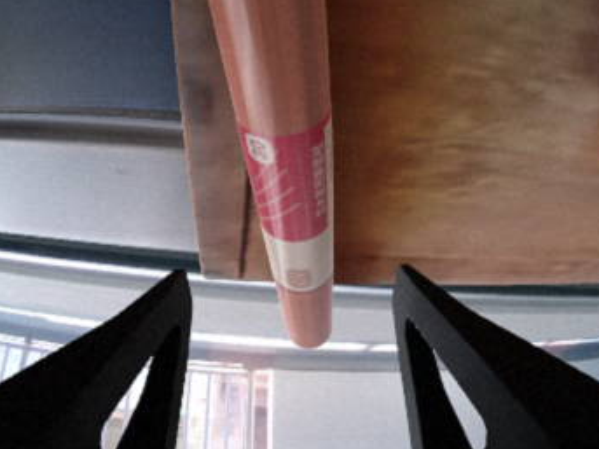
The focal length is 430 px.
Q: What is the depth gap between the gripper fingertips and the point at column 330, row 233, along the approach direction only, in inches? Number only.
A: 2.4
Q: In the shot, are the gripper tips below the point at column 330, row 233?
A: yes
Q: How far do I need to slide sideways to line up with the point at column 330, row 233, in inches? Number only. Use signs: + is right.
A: +0.7
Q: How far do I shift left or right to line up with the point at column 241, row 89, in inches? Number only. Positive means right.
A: -0.6
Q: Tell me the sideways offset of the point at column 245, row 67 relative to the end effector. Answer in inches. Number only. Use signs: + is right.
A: -0.5
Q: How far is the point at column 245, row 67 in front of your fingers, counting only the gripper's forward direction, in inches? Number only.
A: 1.0
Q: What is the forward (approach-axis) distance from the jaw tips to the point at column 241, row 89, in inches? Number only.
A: 1.2
